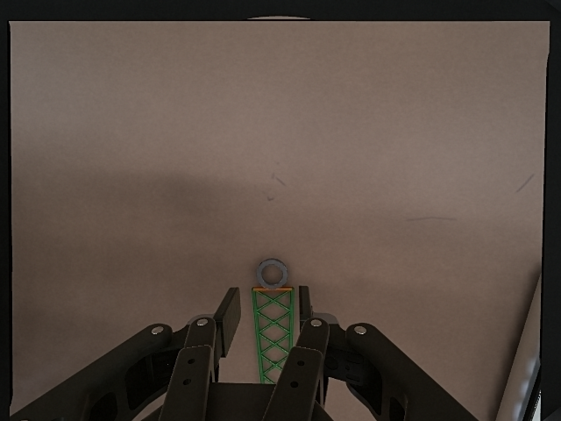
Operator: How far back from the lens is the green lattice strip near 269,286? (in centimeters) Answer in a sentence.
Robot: The green lattice strip near 269,286 appears at a camera distance of 22.0 cm.
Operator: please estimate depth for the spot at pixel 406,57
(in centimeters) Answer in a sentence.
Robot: Measured from the camera, the spot at pixel 406,57 is 19.3 cm away.
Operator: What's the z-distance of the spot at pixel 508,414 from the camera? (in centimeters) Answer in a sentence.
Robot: The range from the camera to the spot at pixel 508,414 is 21.6 cm.
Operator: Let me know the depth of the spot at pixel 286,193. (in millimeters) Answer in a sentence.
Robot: Along the camera's viewing axis, the spot at pixel 286,193 is 213 mm out.
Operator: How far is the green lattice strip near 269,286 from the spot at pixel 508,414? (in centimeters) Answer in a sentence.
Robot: The vector from the green lattice strip near 269,286 to the spot at pixel 508,414 has a length of 22.8 cm.
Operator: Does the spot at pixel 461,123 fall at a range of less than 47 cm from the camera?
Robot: yes
